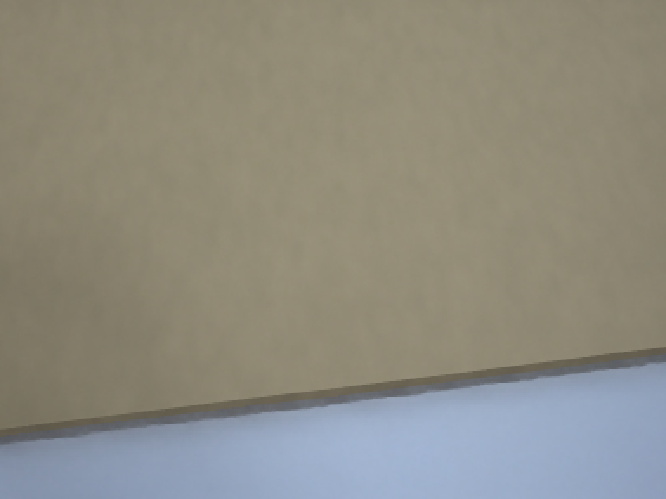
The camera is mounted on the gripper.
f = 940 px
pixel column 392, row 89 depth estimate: 11.8 cm
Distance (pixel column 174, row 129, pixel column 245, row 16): 2.1 cm
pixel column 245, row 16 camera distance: 12.6 cm
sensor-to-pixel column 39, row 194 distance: 11.2 cm
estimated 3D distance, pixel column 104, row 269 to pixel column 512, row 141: 5.0 cm
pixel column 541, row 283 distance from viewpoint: 10.2 cm
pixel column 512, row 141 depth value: 11.3 cm
